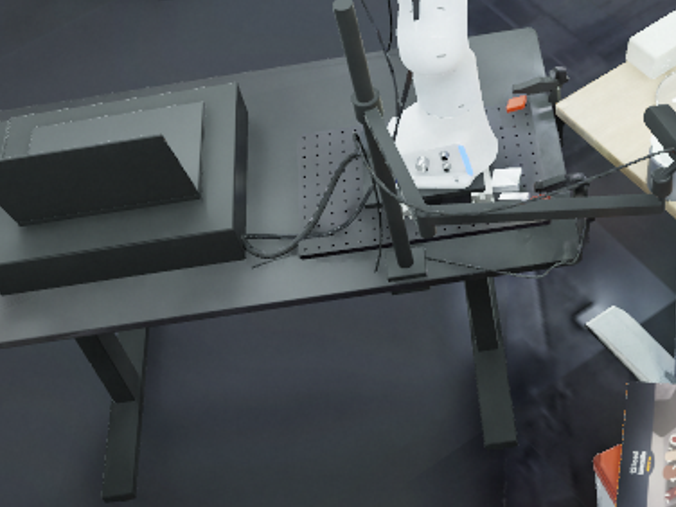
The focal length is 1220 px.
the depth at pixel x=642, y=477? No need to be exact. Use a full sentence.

The depth at pixel x=642, y=477 is 1.9 meters.

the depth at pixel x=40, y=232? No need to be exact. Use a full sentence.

The depth at pixel x=40, y=232 is 2.3 meters.

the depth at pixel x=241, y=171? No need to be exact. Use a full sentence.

The depth at pixel x=241, y=171 is 2.3 meters.

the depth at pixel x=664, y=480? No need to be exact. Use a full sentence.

The depth at pixel x=664, y=480 is 1.9 meters.

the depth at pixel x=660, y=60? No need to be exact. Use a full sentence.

The depth at pixel x=660, y=60 is 2.3 meters.

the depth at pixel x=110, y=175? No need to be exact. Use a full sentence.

The depth at pixel x=110, y=175 is 2.1 meters.

